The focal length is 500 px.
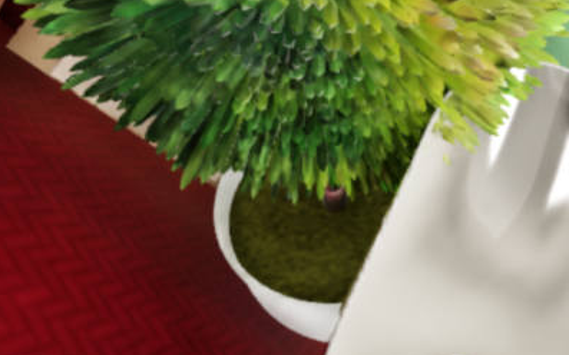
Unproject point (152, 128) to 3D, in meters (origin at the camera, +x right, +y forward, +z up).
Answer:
(-0.029, 0.118, 0.011)

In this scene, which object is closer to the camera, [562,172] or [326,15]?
[326,15]

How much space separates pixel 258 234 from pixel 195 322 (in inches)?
1.61

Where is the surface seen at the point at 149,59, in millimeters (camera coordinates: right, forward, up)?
(-26, 105, 23)

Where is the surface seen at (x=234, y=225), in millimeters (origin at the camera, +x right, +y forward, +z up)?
(-20, 206, -20)

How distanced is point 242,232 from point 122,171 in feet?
0.195

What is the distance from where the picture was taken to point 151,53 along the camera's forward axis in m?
0.105

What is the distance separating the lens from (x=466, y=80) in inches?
3.66

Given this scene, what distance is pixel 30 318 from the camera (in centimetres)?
14.6

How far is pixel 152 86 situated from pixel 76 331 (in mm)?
86

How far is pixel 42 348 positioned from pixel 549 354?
0.536 ft

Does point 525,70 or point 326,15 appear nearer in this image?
point 326,15

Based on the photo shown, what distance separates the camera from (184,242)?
218 millimetres

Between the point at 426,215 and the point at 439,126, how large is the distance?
0.107 ft

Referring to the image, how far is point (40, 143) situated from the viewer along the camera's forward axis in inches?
7.64

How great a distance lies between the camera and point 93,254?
0.178m

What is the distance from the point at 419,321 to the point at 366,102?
10.9 centimetres

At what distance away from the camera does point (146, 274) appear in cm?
18.9

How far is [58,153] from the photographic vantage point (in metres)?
0.198

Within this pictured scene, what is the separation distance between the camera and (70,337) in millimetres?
151
